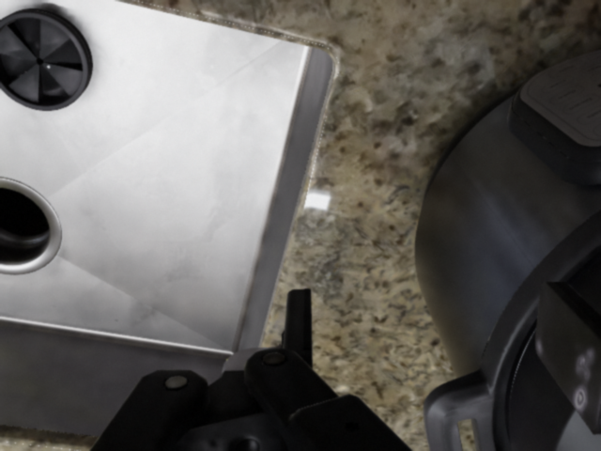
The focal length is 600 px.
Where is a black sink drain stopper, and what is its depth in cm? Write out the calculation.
Pixel: (67, 58)
Endpoints: (46, 10), (46, 110)
Span in pixels = 110 - 10 = 100 px
Actual span ~ 8.5 cm
Depth = focal length * actual span / span in pixels = 600 * 8.5 / 100 = 51.0 cm
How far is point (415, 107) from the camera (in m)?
0.410
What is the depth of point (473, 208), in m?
0.329
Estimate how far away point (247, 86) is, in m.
0.553
